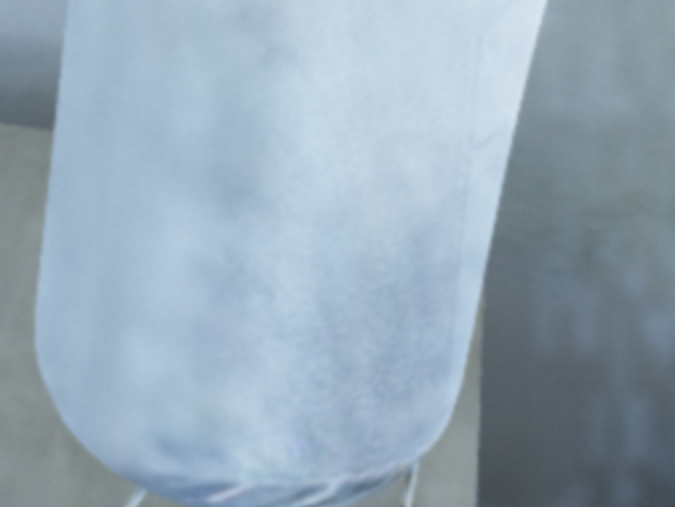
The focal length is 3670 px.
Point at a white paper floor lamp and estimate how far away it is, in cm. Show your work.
Position in the image: (340, 316)
Endpoints: (35, 314), (474, 314)
Span in pixels = 474 - 35 = 439 px
Physical span ≈ 26.9 cm
Distance from the camera = focal length * physical span / span in pixels = 3670 * 26.9 / 439 = 224.9 cm
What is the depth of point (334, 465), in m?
2.251
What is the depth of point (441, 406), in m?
2.304
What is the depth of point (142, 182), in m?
2.098
